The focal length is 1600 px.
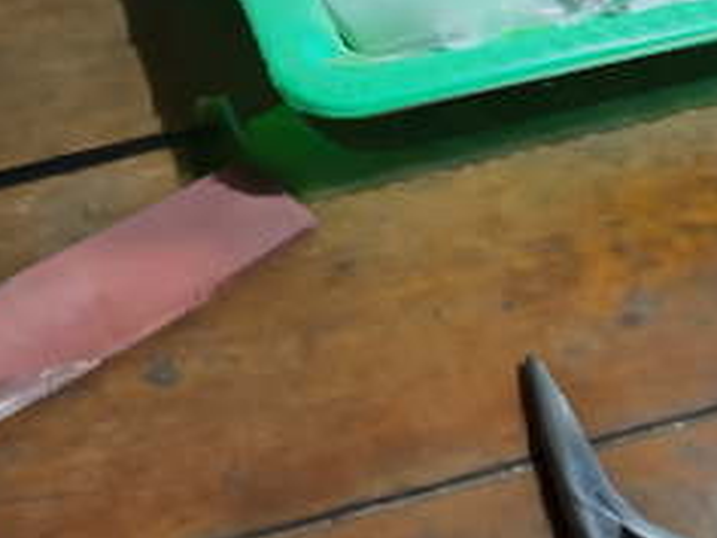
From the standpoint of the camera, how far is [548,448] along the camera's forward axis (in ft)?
1.15

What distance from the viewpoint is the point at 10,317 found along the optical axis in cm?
36.7

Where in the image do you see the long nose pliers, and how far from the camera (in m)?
[566, 451], 0.349 m

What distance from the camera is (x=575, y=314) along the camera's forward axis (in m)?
0.38

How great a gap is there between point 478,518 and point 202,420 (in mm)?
65

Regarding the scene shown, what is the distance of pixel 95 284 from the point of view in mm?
373

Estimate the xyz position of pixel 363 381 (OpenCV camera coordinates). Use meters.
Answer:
(0.001, 0.025, 0.366)

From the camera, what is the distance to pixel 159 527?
344mm

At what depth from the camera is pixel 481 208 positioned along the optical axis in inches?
15.64

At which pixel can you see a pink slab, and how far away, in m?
(4,348), 0.362 m

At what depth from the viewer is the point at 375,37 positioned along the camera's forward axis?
1.331 feet

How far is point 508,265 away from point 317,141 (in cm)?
6.1

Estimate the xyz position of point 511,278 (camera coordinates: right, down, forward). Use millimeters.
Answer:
(37, 2, 384)

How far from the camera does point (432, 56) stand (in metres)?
0.38

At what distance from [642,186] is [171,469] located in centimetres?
13.8
